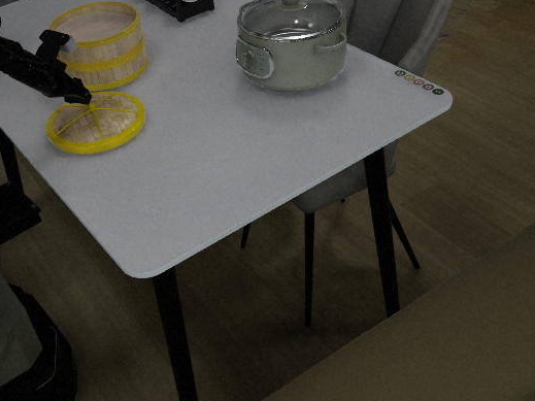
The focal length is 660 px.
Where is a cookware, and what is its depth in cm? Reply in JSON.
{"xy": [311, 8], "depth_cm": 138.7}
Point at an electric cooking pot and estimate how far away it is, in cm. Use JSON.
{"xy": [266, 70], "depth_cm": 139.0}
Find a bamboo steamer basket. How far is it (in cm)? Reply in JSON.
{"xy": [97, 48], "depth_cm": 146.8}
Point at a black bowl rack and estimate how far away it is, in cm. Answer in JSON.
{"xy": [172, 4], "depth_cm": 178.2}
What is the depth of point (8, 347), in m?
1.565
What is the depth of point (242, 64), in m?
1.436
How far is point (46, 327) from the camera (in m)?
1.780
